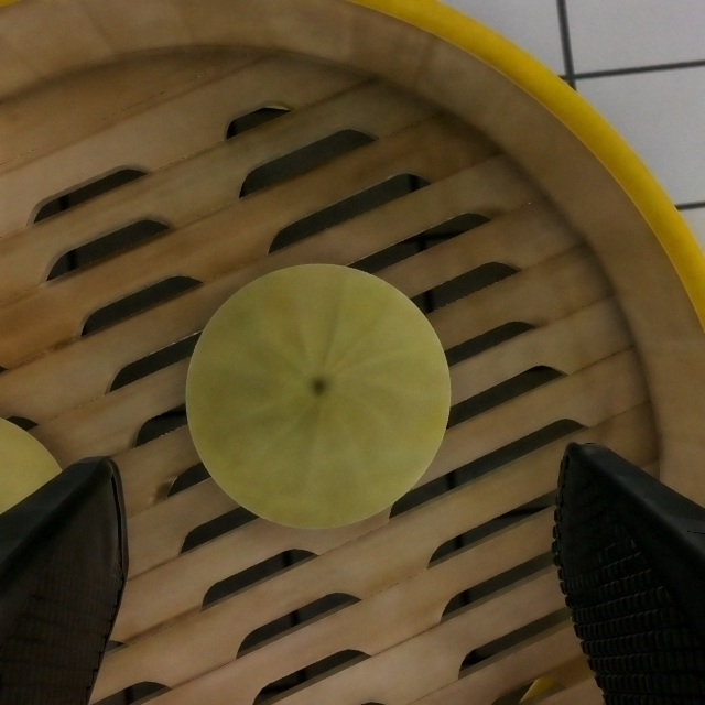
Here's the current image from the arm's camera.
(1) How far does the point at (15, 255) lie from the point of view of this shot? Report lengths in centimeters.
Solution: 16.5 centimeters.
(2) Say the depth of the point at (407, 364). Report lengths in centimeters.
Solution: 13.5 centimeters.
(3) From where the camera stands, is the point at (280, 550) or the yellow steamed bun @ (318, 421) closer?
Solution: The yellow steamed bun @ (318, 421).
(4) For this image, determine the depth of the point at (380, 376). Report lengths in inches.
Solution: 5.2 inches.
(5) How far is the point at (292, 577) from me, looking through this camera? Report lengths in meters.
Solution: 0.169 meters.
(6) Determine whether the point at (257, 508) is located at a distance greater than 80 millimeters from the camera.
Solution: Yes.
